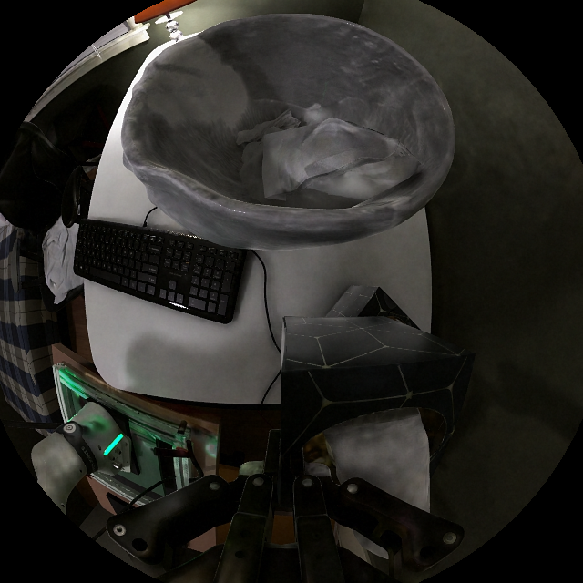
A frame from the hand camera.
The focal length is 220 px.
Of the used tissues @ 271,172 and point 356,254, which is a longer way from the camera?
Answer:
Point 356,254.
I'd like the distance from the camera to the black keyboard @ 132,263.
Answer:
348 mm.
Distance from camera to point 332,254 minus distance to point 169,215: what is it?
Answer:
229 mm.
Estimate the depth separation of point 232,372 relative to point 196,178.
Answer:
205 mm.
point 453,148 vs point 293,475, which is further away
Answer:
Point 453,148.
